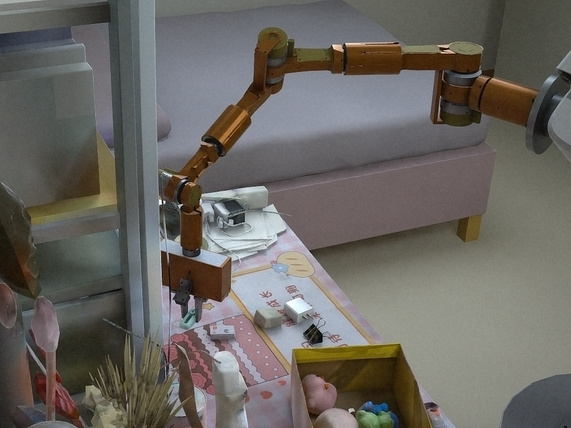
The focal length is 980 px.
### How far do you reckon the black binder clip located at (313, 332) is from the point at (190, 125)?
1.34 meters

### Which of these is closer to the viewer: the black binder clip located at (313, 332) or the point at (62, 161)?
the point at (62, 161)

### How far is the white charger plug located at (300, 311) from where the picture was taken?
2.08 meters

### what depth is the point at (429, 178) at
3.50 meters

### Not the pixel distance, the real one: how far is the point at (429, 178) from the white charger plug located at (300, 311)?
1.53 meters

### Which one is closer to the lens, the point at (180, 134) or the point at (528, 116), in this image?
the point at (528, 116)

